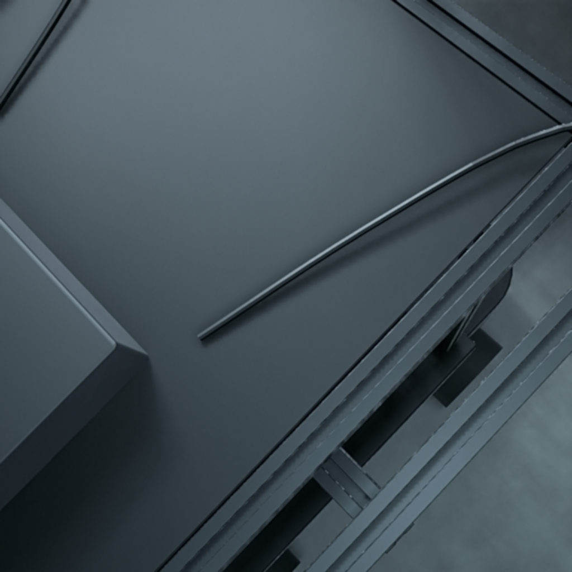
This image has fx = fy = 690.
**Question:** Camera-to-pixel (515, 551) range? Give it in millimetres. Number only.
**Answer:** 1151

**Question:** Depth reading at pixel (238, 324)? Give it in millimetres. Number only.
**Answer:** 549

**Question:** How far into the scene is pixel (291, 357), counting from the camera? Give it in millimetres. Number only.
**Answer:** 536

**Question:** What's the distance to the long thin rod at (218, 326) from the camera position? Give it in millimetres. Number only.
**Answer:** 543

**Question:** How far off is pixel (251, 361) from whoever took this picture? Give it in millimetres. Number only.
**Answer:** 540

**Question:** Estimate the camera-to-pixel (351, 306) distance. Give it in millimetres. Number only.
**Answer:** 539

